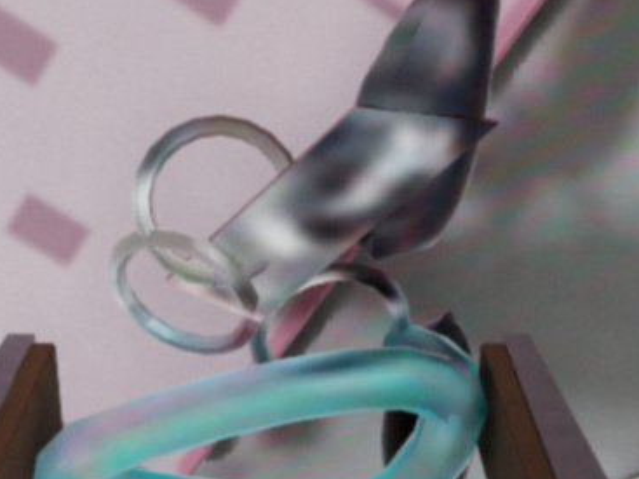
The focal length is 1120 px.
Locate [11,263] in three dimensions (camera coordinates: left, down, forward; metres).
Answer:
(0.056, 0.004, 0.201)

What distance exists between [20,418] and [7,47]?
0.255 ft

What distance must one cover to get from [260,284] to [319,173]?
0.017 m

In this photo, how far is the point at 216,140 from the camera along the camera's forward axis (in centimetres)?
19.3

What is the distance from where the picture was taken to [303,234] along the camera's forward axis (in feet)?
0.472

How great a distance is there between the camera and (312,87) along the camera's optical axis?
0.622 ft

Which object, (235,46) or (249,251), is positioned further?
(235,46)

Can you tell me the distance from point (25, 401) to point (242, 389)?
2.7 cm

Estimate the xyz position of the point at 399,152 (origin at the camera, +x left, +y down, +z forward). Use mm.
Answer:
(-10, -11, 141)

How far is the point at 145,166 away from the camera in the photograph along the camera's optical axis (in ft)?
0.475

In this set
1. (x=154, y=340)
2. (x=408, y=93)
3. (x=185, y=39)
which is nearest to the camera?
(x=408, y=93)

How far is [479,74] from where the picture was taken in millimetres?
142

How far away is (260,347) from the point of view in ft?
0.497

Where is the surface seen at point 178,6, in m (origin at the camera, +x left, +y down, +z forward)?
(0.023, -0.039, 0.184)

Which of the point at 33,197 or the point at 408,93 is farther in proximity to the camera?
the point at 33,197

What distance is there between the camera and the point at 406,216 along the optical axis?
0.475 feet

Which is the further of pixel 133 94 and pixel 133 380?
pixel 133 380

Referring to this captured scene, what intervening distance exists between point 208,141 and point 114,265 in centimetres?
4.8

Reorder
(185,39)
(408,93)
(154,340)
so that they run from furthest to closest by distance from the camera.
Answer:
(154,340) > (185,39) > (408,93)

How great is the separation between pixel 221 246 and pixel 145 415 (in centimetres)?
2.3

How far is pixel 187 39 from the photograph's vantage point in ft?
0.611

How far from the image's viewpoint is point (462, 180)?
5.79 inches
